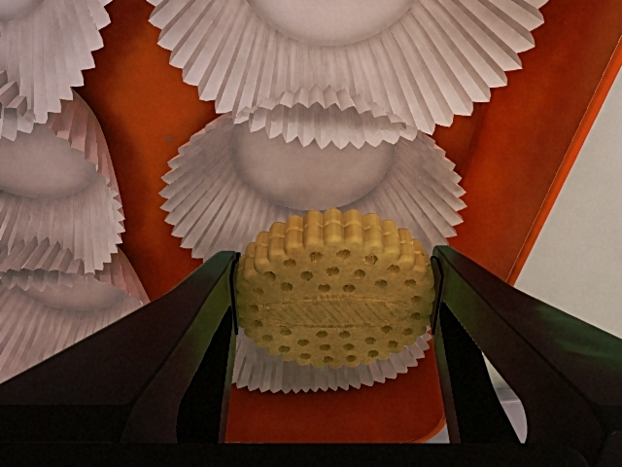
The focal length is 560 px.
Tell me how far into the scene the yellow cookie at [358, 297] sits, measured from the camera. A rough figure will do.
About 13 centimeters

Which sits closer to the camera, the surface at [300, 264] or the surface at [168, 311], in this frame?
The surface at [168, 311]

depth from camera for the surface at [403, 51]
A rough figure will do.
About 14 centimeters

